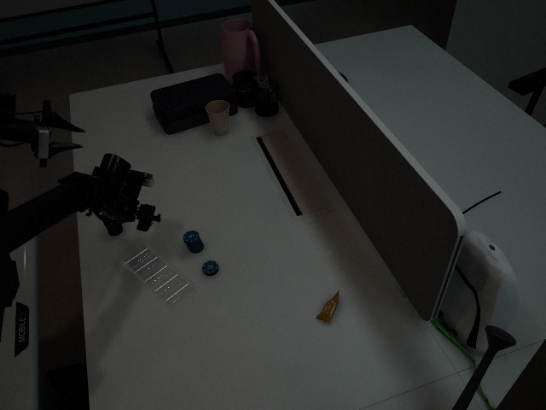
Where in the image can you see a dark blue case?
[180, 125]

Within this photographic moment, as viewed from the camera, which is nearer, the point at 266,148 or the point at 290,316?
the point at 290,316

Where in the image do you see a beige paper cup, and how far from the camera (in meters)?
(221, 124), 1.493 meters

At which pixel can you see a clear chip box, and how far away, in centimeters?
(163, 275), 114.0 centimeters

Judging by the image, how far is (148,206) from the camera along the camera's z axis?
42.01 inches

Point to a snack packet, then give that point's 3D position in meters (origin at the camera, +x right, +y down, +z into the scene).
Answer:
(328, 313), at (0.122, 0.238, 1.034)

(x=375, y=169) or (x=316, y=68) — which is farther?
(x=316, y=68)

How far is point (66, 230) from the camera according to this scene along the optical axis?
2290 mm

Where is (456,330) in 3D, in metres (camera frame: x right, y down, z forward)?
(0.382, 0.262, 0.984)

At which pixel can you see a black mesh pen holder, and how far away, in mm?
(258, 108), 1581 mm

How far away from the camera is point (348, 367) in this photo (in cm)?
95.9

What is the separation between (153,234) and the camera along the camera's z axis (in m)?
1.239

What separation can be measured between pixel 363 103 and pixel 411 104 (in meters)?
0.667

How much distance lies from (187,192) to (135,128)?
1.267 ft

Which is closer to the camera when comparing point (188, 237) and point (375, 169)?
point (375, 169)

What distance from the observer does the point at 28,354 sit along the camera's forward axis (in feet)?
3.328

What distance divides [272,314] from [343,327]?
157 millimetres

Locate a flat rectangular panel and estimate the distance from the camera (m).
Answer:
(283, 161), 1.424 m

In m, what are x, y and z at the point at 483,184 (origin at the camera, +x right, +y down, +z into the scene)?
(0.588, -0.058, 1.323)

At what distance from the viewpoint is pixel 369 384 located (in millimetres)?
933

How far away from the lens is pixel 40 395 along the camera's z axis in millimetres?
1360

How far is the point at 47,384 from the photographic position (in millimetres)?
1442

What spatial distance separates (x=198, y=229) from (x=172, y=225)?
0.235 ft
